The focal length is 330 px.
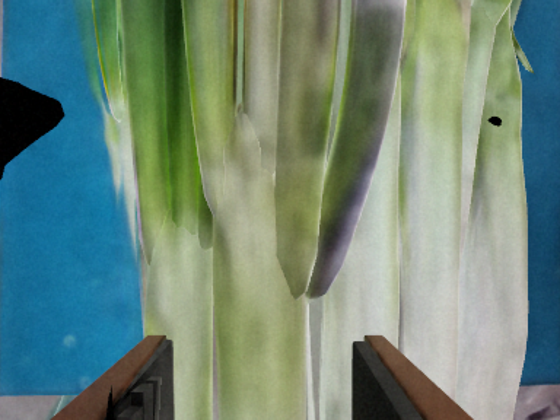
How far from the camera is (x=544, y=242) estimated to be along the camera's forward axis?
0.258 metres

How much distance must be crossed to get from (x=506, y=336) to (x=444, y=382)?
0.173ft

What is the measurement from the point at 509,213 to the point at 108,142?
244mm

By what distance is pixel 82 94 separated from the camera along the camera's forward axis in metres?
0.227

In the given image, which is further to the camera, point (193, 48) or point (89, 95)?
point (89, 95)

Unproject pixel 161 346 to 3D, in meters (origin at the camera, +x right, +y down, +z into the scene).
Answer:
(-0.025, 0.028, 0.068)

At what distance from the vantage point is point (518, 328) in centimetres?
16.1

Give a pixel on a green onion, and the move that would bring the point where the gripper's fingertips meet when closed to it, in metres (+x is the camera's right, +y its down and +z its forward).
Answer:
(104, 10), offset (-0.092, -0.150, 0.103)

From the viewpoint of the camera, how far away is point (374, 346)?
2.70 inches

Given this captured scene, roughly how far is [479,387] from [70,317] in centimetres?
25.3

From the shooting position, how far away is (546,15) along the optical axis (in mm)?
258

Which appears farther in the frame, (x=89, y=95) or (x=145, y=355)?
(x=89, y=95)

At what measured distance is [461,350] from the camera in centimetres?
17.1

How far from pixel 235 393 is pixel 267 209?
5.7 centimetres

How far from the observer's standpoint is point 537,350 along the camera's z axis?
257mm

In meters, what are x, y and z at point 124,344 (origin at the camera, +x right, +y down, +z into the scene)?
(-0.109, 0.095, 0.228)

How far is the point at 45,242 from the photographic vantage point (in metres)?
0.225

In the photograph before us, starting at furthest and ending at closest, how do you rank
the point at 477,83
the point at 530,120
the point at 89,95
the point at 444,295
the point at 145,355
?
1. the point at 530,120
2. the point at 89,95
3. the point at 477,83
4. the point at 444,295
5. the point at 145,355
